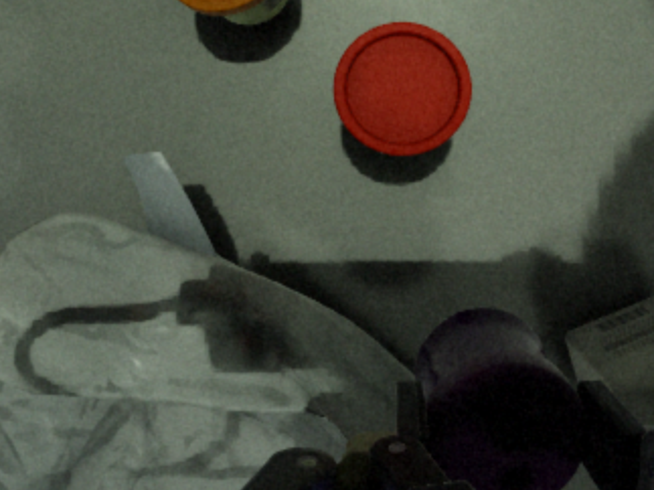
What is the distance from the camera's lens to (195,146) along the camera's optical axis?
0.889 ft

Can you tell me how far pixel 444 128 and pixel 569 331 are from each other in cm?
12.9

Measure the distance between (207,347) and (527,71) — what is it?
0.186 metres

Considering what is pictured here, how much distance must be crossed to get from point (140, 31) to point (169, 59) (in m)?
0.022

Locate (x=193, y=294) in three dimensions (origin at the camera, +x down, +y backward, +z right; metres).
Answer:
(0.017, -0.198, -0.047)

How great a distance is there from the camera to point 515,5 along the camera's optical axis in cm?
24.7

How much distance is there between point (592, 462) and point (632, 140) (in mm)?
178

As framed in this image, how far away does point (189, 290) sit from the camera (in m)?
0.199

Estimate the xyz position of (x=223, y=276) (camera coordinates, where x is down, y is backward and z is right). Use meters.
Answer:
(0.011, -0.208, -0.038)

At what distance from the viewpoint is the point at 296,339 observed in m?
0.215

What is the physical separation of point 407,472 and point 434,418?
0.038 meters

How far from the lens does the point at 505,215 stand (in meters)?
0.263

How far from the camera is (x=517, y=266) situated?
0.266 metres

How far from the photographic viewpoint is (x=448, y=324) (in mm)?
183

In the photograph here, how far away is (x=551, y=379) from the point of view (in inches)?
5.21

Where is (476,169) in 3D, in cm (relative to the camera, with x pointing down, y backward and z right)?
(-3.6, -26.1, 6.9)

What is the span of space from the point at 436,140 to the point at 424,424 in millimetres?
114

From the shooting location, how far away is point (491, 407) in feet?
0.431
